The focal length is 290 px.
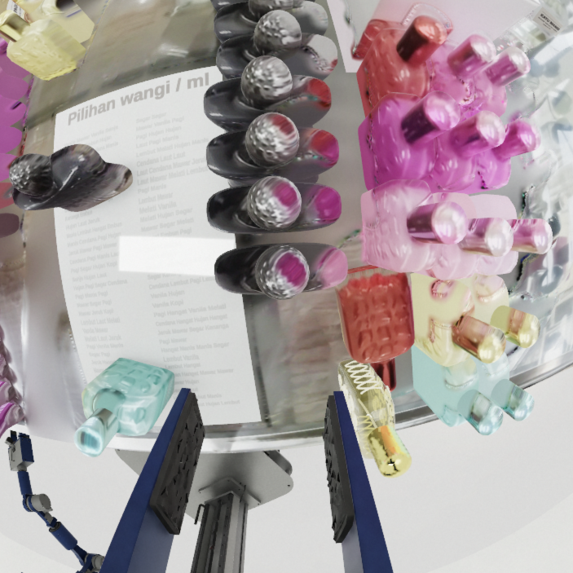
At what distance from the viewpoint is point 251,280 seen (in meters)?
0.147

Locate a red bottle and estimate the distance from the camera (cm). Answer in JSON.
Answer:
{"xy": [393, 58], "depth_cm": 14.0}

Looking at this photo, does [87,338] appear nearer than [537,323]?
No

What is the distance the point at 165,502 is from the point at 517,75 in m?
0.286

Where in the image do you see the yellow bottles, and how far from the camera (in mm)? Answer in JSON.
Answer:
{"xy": [456, 331], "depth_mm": 162}

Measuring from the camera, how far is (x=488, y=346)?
0.133 metres

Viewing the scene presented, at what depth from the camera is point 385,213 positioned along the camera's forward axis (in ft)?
0.579

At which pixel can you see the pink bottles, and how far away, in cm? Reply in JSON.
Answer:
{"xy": [409, 230], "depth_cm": 15.2}

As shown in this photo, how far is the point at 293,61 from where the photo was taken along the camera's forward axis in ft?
0.443

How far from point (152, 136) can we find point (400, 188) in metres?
0.202

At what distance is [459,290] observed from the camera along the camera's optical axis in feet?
0.555

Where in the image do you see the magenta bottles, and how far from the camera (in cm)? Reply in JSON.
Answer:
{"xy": [394, 123], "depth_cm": 15.0}

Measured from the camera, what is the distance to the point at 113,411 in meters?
0.167

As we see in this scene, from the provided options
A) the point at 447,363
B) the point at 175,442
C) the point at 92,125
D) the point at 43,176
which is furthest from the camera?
the point at 92,125

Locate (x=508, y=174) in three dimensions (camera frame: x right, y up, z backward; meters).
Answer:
(0.155, 0.079, -0.153)

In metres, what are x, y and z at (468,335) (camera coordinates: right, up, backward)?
(0.108, -0.029, -0.149)

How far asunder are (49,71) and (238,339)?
1.135 feet

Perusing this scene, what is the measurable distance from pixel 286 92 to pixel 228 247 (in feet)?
0.429

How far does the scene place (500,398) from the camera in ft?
0.540

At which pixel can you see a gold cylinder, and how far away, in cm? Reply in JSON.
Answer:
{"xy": [381, 445], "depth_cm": 15.8}

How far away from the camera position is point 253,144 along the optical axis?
12.2 cm

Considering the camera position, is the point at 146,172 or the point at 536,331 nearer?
the point at 536,331
